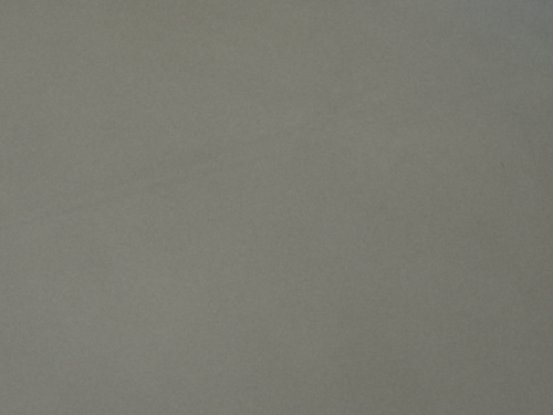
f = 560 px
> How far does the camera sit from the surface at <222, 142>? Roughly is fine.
~9 inches
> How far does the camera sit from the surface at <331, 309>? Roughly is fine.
~7 inches
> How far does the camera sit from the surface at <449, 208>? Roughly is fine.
~9 inches
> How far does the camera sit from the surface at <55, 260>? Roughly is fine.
~7 inches
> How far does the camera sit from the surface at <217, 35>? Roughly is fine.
~10 inches
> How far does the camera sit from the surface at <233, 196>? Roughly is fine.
~8 inches
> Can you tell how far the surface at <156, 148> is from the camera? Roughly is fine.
~8 inches
